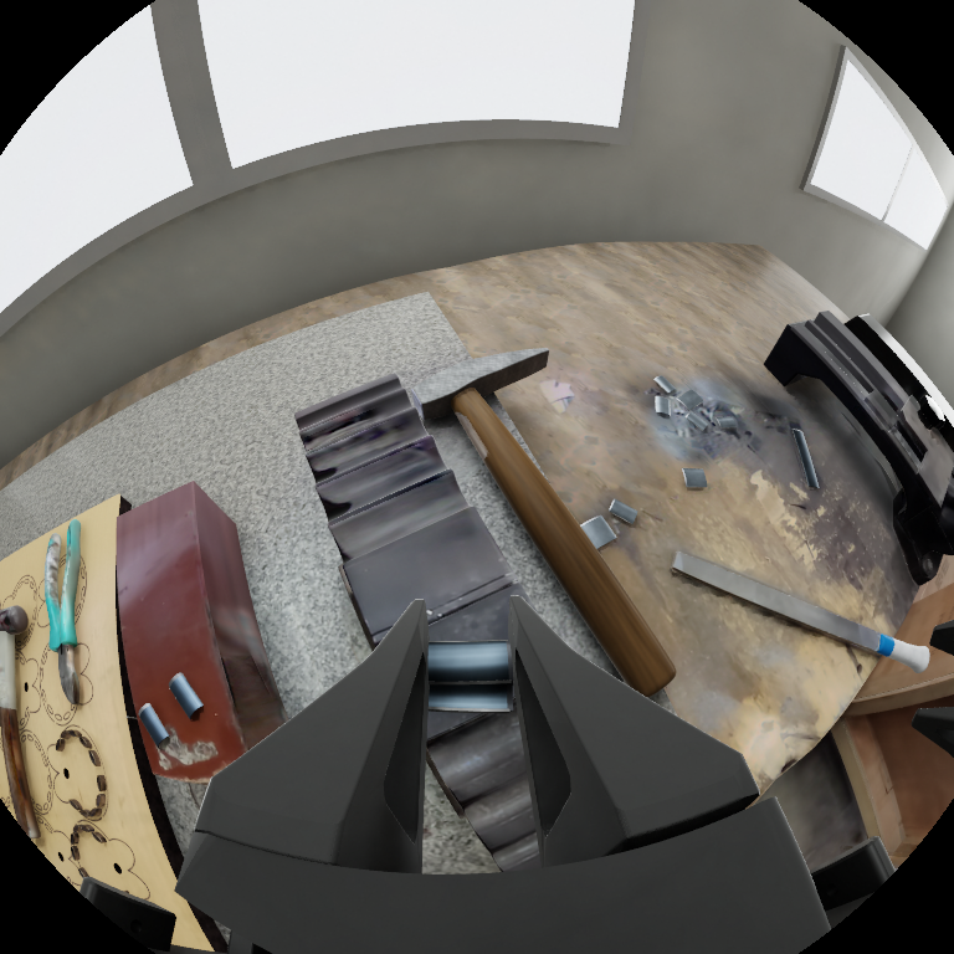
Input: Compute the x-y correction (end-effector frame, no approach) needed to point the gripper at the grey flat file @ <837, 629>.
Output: right 0.338 meters and down 0.147 meters
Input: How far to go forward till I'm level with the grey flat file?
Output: about 0.061 meters
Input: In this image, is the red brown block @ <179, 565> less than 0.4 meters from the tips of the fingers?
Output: yes
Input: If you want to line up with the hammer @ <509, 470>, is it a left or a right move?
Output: right
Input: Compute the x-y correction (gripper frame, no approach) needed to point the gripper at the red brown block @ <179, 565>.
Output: left 0.174 meters and down 0.048 meters
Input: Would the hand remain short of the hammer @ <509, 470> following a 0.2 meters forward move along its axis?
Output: no
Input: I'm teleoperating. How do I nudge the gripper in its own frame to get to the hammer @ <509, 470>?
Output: right 0.034 meters, down 0.031 meters and forward 0.171 meters
